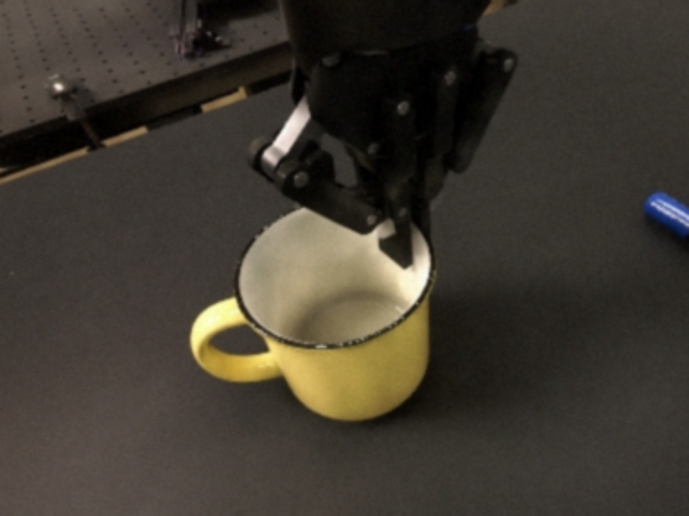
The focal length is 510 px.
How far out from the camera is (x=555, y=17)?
581 mm

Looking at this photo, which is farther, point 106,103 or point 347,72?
point 106,103

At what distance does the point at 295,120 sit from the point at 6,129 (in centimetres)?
48.3

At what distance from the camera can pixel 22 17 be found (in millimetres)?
769

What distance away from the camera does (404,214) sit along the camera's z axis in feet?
0.763

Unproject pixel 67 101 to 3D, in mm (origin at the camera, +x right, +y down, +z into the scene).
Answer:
(-266, -152, 520)

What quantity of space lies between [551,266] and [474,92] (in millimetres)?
155

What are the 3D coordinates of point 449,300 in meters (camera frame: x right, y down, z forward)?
(0.069, 0.027, 0.326)

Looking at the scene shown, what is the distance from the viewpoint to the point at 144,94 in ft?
1.878

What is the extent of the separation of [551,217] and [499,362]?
132 mm

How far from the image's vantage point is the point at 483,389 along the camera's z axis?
0.922 feet

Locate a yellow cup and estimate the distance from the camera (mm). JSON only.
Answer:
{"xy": [352, 310], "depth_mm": 320}

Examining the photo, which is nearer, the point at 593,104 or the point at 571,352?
the point at 571,352

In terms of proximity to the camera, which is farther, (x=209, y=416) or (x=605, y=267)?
(x=605, y=267)

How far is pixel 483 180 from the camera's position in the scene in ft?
1.318

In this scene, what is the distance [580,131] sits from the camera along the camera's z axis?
427mm

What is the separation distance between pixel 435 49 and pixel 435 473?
199mm

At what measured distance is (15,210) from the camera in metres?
0.458
